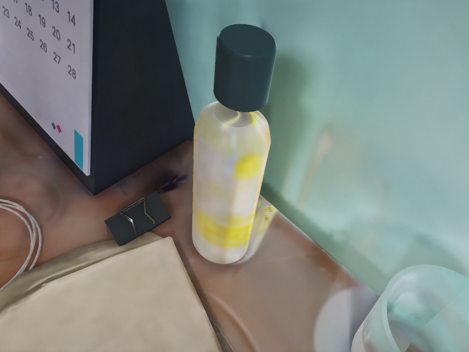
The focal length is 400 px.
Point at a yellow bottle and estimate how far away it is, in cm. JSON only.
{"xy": [234, 201], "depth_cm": 17.7}
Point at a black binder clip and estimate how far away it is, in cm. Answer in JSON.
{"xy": [131, 220], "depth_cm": 22.4}
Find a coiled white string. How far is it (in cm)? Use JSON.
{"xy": [22, 268], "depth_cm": 20.8}
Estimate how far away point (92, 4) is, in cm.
17.0
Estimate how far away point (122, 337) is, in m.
0.184
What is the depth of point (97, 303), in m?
0.193
